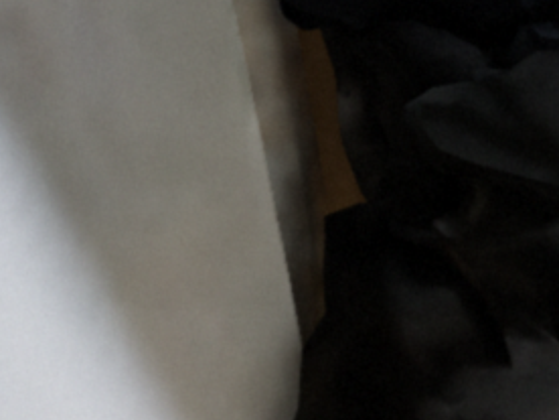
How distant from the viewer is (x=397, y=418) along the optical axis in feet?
0.610

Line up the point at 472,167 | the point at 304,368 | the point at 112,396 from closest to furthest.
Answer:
the point at 472,167 → the point at 304,368 → the point at 112,396

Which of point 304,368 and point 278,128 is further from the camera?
point 278,128

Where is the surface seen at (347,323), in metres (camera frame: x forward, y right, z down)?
(0.202, 0.018, 0.031)

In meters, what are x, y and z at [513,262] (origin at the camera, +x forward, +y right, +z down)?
(0.178, 0.055, 0.012)

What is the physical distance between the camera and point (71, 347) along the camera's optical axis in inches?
8.54

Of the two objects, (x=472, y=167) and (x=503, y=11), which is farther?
(x=503, y=11)

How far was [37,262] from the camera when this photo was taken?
21.2 cm

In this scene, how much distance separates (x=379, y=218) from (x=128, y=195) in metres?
0.079

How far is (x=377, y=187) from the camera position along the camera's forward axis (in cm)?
31.0

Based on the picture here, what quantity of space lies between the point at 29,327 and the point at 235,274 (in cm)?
6.8

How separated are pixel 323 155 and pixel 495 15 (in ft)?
0.840

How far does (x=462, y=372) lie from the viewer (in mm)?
184

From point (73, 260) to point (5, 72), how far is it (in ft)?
0.197

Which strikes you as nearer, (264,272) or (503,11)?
(264,272)

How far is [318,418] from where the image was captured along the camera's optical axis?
193mm

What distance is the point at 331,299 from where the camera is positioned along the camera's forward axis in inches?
8.23

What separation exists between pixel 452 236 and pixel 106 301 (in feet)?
0.331

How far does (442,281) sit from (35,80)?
0.131 metres

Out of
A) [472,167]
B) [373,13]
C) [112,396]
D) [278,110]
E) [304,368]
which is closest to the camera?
[472,167]

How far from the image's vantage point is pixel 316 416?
193 mm

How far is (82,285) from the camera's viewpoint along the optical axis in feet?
0.698

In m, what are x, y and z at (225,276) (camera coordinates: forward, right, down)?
(0.209, -0.016, 0.019)
